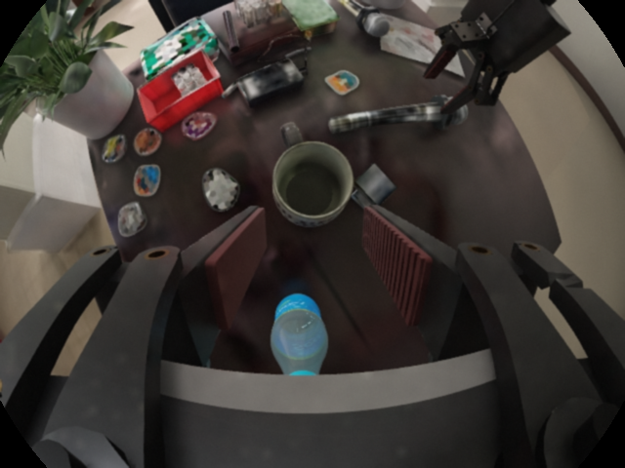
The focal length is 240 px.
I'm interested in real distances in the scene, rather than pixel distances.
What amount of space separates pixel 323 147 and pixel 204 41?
32.4 cm

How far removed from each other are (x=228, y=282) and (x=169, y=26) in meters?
1.096

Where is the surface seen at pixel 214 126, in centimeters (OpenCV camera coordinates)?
(-16.6, -18.2, 36.2)

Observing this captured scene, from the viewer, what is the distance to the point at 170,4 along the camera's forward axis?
443 millimetres

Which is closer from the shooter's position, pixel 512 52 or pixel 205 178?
pixel 512 52

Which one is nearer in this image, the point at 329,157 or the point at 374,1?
the point at 329,157

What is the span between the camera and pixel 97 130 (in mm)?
311

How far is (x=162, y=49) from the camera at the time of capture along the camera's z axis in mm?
307

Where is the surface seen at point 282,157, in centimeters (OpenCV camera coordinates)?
(-3.5, -9.0, 27.4)

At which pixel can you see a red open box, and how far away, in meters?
(156,109), 0.353 meters

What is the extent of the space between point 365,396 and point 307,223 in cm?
28.8

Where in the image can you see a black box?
(278, 83)

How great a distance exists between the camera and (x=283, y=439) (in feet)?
0.051

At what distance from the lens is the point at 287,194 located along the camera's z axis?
0.356 meters

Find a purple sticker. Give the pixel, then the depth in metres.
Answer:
[199, 130], 0.360 metres

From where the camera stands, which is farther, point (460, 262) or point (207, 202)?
point (207, 202)

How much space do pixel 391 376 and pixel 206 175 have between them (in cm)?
39.5

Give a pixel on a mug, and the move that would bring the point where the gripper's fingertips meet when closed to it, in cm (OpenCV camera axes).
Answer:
(324, 182), offset (1.7, -7.3, 23.6)

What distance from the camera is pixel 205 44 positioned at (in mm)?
315

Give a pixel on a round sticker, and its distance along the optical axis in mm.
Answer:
(146, 140), 351 mm

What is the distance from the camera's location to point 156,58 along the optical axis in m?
0.306

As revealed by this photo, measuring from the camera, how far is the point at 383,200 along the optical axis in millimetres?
344

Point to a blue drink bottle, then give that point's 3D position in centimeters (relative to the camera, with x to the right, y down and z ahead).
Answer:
[302,315], at (-1.1, 8.4, 24.1)
